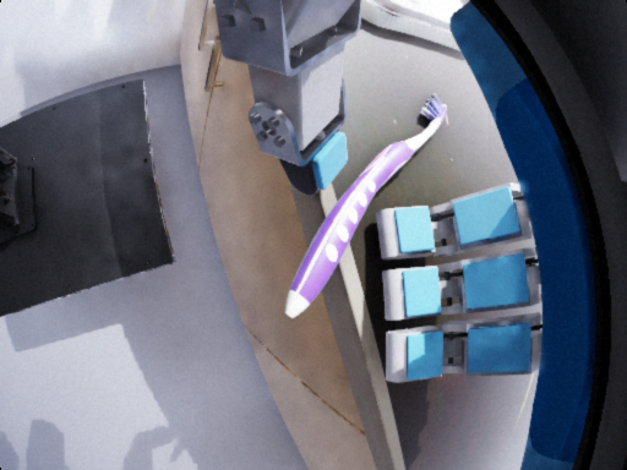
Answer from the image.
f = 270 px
**Question:** Depth reading at the surface at x=339, y=118?
A. 16 cm B. 7 cm C. 11 cm
**Answer:** C.

**Question:** Depth reading at the surface at x=347, y=282?
A. 13 cm B. 7 cm C. 3 cm
**Answer:** A.

**Question:** Depth reading at the surface at x=437, y=196?
A. 61 cm B. 17 cm C. 33 cm
**Answer:** B.

**Question:** Depth reading at the surface at x=425, y=296?
A. 18 cm B. 12 cm C. 7 cm D. 5 cm
**Answer:** B.

